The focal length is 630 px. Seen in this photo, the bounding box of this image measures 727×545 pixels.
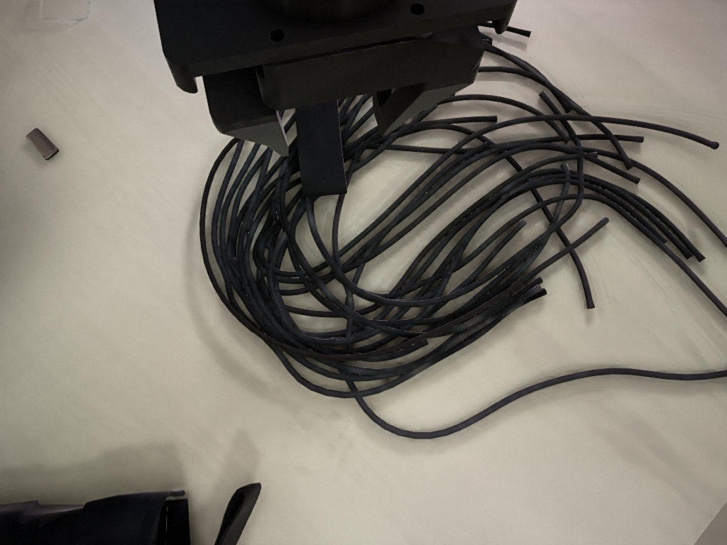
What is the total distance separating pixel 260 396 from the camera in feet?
1.032

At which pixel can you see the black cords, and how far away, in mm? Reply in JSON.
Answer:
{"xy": [492, 302], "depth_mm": 322}

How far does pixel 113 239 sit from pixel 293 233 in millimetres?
97

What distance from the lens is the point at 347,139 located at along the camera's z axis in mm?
357

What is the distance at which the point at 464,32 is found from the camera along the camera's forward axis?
0.640 feet

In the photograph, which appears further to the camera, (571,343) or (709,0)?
(709,0)

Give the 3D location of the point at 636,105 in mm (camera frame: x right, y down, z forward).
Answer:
(163, -100, 375)

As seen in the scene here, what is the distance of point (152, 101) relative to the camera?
1.198 ft

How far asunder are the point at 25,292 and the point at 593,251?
303 mm

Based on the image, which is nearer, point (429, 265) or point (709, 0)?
point (429, 265)

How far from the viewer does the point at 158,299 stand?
12.92 inches

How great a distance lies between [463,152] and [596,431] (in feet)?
0.542

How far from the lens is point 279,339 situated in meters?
0.320

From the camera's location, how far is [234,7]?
175 millimetres

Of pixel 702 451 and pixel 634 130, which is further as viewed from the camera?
pixel 634 130

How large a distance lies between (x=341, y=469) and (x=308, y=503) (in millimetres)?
22

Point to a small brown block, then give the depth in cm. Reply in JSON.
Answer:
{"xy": [34, 137], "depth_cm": 35.2}

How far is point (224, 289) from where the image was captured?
33.1 centimetres

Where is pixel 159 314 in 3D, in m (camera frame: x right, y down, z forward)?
(-0.106, 0.022, 0.326)
